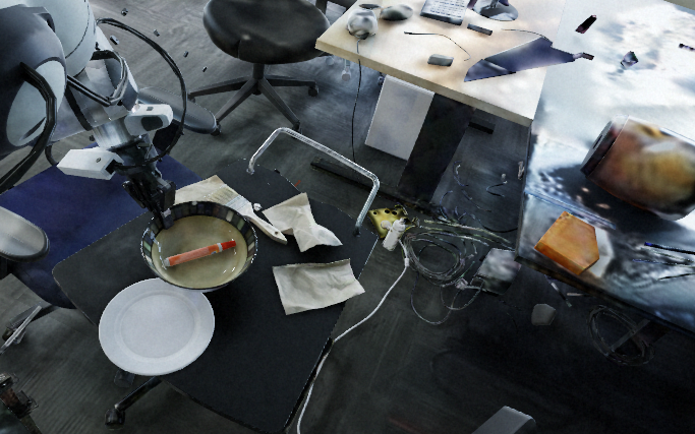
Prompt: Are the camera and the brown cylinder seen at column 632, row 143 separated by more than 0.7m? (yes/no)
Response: yes

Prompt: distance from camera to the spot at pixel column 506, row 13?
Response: around 2.02m

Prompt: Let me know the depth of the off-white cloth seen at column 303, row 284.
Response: around 1.00m

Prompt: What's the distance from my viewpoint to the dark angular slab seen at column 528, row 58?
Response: around 1.67m

